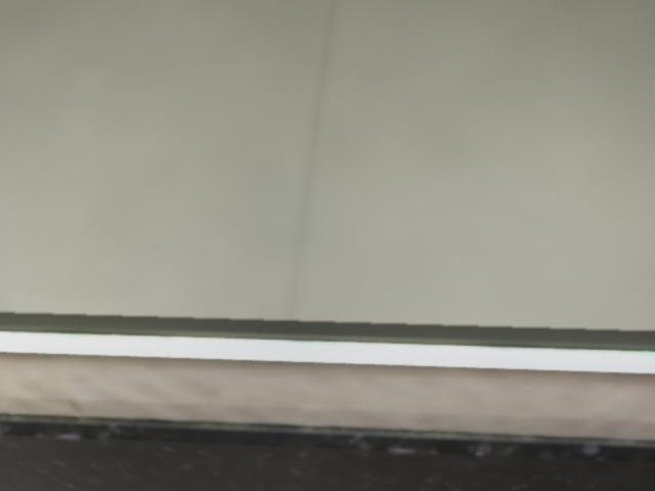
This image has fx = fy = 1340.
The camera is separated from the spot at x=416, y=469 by 734 millimetres.
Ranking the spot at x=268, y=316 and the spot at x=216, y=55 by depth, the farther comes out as the spot at x=268, y=316.
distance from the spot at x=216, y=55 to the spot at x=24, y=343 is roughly 246 millimetres
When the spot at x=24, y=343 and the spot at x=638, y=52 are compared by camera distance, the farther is the spot at x=24, y=343.
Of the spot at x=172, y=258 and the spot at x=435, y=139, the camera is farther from the spot at x=172, y=258.
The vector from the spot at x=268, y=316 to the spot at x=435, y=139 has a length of 160 millimetres.
